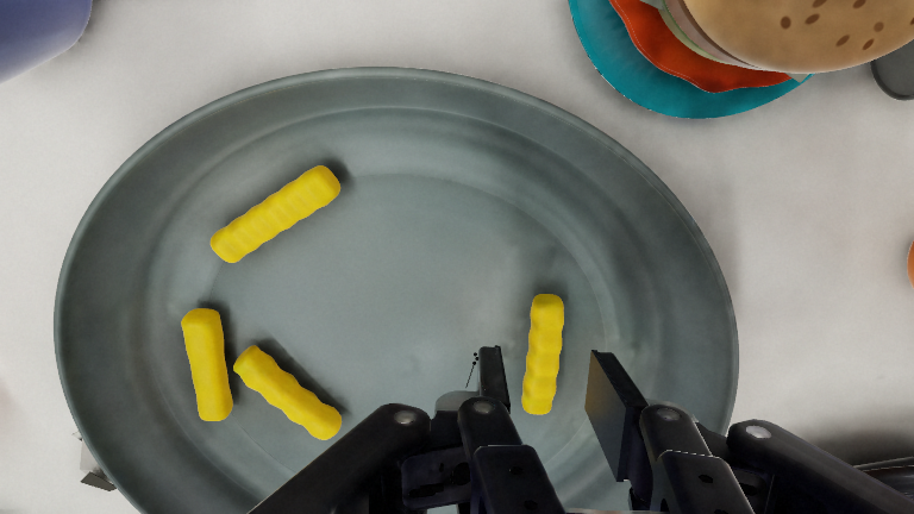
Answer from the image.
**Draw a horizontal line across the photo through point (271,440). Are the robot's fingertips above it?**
yes

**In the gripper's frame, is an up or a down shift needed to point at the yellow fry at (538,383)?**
down

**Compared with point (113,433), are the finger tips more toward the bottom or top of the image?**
top

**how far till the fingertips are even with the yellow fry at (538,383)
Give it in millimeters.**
approx. 39 millimetres

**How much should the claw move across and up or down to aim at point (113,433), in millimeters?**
169 millimetres to the left / 42 millimetres down

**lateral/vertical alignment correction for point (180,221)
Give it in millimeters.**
132 millimetres to the left / 45 millimetres up

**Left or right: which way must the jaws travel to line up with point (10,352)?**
left

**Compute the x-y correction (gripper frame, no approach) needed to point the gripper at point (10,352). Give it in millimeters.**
228 millimetres to the left / 18 millimetres down

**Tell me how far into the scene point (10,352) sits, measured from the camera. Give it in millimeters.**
approx. 232 millimetres

